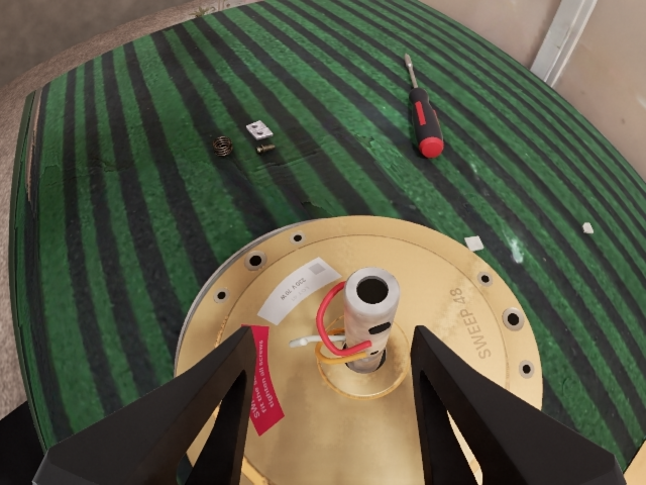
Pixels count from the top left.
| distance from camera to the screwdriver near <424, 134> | 29.7 cm |
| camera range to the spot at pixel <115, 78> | 38.4 cm |
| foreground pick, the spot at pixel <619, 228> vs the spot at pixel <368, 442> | The spot at pixel <368, 442> |
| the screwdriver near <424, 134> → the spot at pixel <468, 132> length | 8.7 cm |
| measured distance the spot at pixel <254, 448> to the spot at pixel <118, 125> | 37.8 cm |
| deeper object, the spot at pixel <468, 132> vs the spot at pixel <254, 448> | The spot at pixel <468, 132> |
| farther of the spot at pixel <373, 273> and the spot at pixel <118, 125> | The spot at pixel <118, 125> |
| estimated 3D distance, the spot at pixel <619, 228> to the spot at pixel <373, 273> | 40.5 cm |
